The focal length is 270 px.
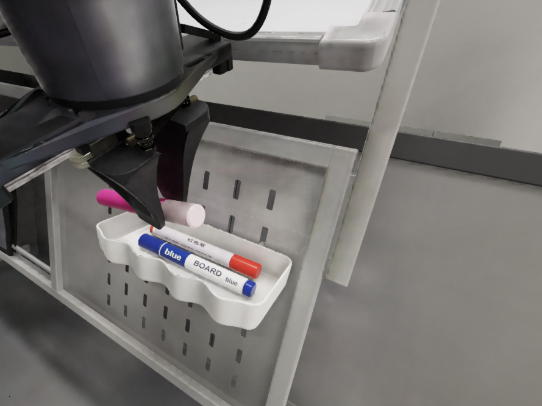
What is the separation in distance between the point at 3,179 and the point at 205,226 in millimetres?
227

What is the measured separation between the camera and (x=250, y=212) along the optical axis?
286 mm

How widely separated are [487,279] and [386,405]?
355 millimetres

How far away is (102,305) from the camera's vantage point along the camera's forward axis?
42.6cm

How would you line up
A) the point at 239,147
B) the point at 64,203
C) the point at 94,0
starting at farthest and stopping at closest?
the point at 64,203 > the point at 239,147 > the point at 94,0

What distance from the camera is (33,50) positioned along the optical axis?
0.080 m

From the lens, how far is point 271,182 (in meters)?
0.271

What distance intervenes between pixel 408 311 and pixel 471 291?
4.45 inches

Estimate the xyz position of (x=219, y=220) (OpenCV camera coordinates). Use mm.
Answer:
(-61, 20, 303)

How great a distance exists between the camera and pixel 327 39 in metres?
0.173

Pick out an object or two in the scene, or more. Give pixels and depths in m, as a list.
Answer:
- white marker (202, 247): 0.286 m
- blue marker (217, 277): 0.251 m

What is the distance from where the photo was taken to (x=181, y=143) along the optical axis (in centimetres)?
13.9

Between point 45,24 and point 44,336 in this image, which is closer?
point 45,24

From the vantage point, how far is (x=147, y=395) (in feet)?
2.287

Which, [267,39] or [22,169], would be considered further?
[267,39]

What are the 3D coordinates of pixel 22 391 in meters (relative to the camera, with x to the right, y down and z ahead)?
(-0.632, 0.476, 0.621)

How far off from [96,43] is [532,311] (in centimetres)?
68.0

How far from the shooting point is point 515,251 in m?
0.496
